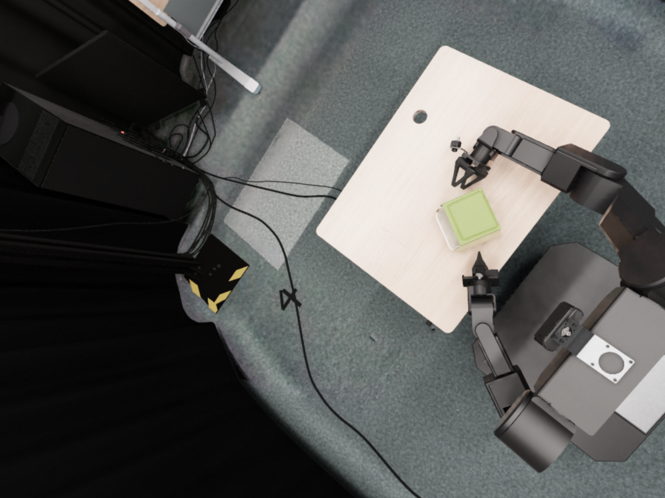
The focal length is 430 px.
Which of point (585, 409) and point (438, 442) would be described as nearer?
point (585, 409)

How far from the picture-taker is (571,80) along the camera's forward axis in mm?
1907

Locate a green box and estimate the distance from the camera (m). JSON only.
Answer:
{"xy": [464, 218], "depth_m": 1.298}

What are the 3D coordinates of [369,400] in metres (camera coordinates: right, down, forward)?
(0.177, 0.734, 2.099)

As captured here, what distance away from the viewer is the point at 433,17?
85.30 inches

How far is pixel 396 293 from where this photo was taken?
147.9 cm

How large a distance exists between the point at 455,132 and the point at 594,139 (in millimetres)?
405

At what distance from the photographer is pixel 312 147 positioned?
234.9 centimetres

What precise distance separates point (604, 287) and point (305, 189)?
143.6cm

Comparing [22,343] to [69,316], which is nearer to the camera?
[22,343]

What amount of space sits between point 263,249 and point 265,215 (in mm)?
196

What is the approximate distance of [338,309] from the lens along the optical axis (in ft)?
7.228

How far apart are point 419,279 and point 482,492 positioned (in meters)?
1.093

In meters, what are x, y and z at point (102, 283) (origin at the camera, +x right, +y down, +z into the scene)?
(-1.178, 0.176, 2.176)

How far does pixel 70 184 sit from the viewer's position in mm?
1895

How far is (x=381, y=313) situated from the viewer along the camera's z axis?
6.953 feet

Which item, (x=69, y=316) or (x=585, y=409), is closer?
(x=585, y=409)

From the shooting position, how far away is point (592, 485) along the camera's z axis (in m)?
1.739
